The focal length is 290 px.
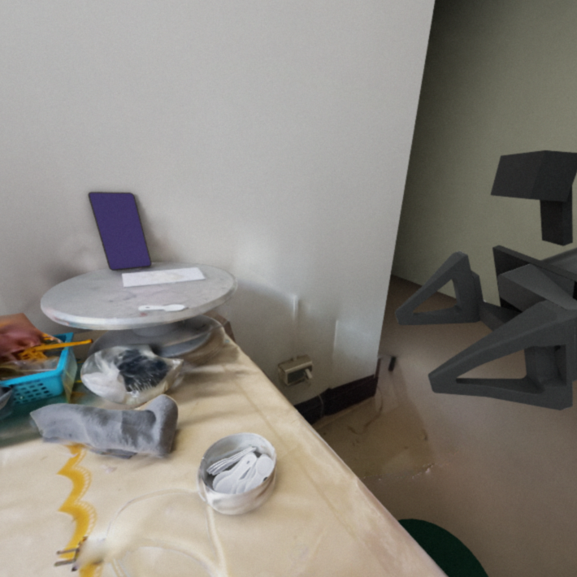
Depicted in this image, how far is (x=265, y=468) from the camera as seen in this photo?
1.302 feet

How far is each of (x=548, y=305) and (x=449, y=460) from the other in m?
1.473

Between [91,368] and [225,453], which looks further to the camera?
[91,368]

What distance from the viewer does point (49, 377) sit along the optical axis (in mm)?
535

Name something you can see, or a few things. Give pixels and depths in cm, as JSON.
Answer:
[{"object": "grey cake turntable", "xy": [200, 331], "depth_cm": 72.2}, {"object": "grey towel", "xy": [119, 438], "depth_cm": 43.7}, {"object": "phone", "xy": [132, 242], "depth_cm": 78.6}]

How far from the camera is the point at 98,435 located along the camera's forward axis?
0.444 m

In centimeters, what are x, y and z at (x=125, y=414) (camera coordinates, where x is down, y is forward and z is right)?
(20.2, 48.1, -23.9)

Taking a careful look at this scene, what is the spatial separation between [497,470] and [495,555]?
0.393 metres

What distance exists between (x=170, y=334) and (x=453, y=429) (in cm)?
147.0

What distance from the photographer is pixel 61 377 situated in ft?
1.783

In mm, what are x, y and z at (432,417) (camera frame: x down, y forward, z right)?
(732, 1446, 816)

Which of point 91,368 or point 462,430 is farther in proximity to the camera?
point 462,430

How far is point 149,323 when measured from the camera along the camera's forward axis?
544 millimetres

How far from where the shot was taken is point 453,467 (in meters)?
1.154

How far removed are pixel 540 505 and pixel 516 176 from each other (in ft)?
5.107

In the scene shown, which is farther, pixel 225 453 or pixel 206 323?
pixel 206 323

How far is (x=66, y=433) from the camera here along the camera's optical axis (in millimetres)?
477

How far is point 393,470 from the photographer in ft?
3.834
